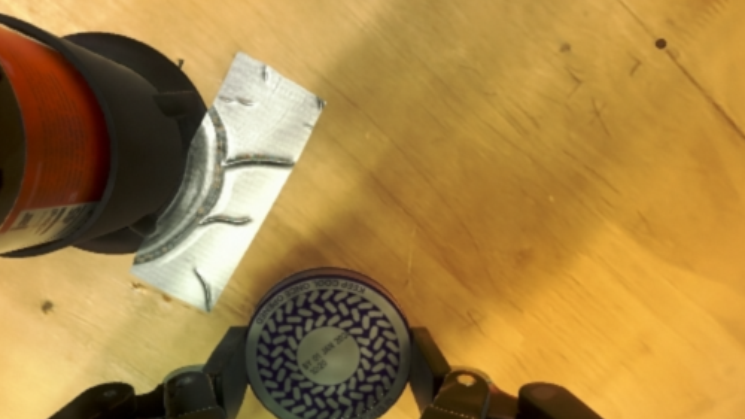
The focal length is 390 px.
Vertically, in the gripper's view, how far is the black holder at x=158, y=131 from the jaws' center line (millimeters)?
85 up
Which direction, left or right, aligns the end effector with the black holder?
left
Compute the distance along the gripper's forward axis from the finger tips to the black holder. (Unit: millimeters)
15
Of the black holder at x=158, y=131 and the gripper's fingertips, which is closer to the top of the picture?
the black holder at x=158, y=131
